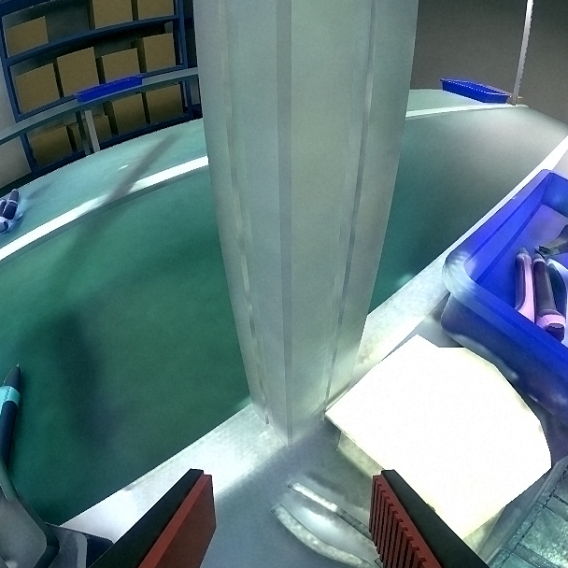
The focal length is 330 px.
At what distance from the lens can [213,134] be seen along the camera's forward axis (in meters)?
0.085

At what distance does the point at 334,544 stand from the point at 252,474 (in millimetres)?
65

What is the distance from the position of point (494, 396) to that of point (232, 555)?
0.193 m

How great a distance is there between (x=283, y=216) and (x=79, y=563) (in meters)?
0.187

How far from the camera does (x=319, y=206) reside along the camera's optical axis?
0.083 metres

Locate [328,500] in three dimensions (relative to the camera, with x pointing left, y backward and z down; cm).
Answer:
(-2.4, -15.8, 12.3)

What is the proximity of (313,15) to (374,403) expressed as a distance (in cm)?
19.5

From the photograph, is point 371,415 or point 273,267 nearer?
point 273,267

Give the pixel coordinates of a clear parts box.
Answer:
(560, 506)

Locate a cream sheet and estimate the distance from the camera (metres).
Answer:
(470, 433), 0.164 metres

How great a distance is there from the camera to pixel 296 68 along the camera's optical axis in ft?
0.181

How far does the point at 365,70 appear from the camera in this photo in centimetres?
6.9

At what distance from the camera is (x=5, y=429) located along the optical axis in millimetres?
177

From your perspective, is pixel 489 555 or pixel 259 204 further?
pixel 489 555

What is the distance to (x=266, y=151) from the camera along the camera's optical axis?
0.070 meters

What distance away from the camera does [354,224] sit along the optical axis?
10.1 centimetres

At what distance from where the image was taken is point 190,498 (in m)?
0.072

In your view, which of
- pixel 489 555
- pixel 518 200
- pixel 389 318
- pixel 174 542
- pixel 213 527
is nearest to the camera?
pixel 174 542

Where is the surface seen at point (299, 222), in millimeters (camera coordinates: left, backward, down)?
(-4, -81, -15)
